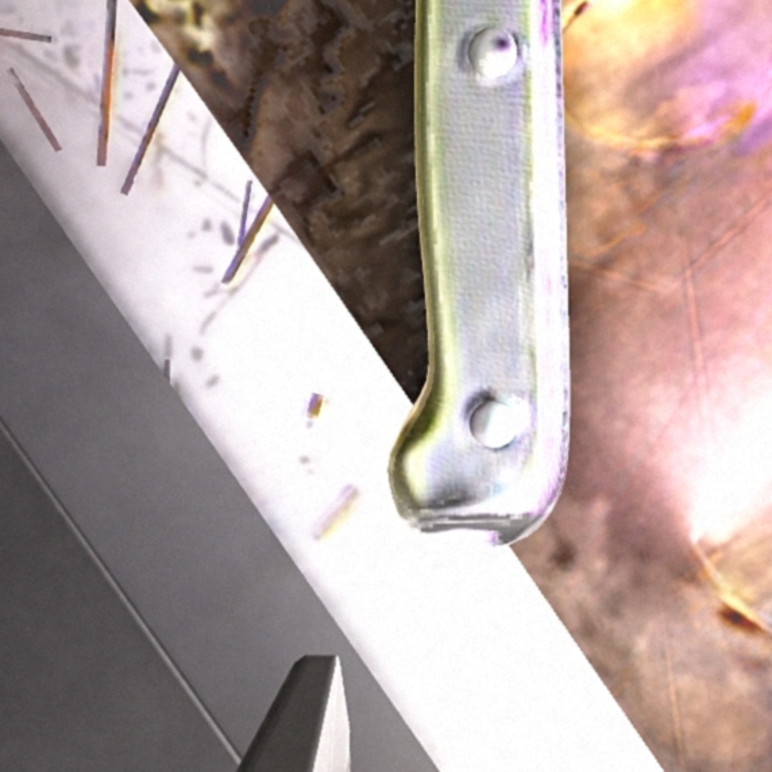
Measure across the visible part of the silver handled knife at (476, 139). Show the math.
Physical span ≈ 1.8 cm
Edges: (415, 136), (564, 145)
Apparent span = √((564 − 415)² + (145 − 136)²) = 149 px
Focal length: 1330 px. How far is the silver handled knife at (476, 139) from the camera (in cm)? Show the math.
Depth = focal length × physical span ÷ apparent span = 1330 × 1.8 ÷ 149 = 16.1 cm
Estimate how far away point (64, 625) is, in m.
0.556
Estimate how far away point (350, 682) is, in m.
0.735
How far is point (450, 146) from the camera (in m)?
0.161
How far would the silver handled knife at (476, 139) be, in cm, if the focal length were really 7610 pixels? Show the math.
Depth = focal length × physical span ÷ apparent span = 7610 × 1.8 ÷ 149 = 91.9 cm
